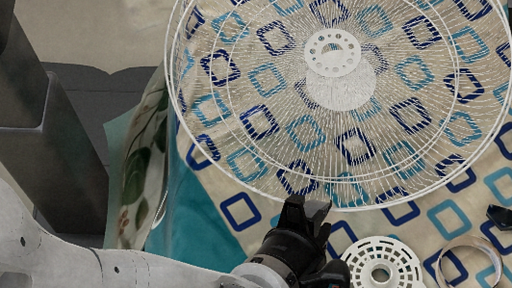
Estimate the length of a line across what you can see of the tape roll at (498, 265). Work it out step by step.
True size ≈ 8.7 cm
Edge pixels: (441, 250), (495, 286)
Size in the image = √((495 - 441)² + (286 - 250)²) = 65 px
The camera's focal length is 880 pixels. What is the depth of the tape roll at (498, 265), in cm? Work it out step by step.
Depth = focal length × true size / size in the image = 880 × 8.7 / 65 = 117.8 cm
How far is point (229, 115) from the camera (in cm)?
124.1
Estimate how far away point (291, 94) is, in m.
1.25
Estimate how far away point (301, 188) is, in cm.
119.3
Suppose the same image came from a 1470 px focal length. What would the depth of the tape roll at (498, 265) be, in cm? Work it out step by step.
Depth = focal length × true size / size in the image = 1470 × 8.7 / 65 = 196.8 cm
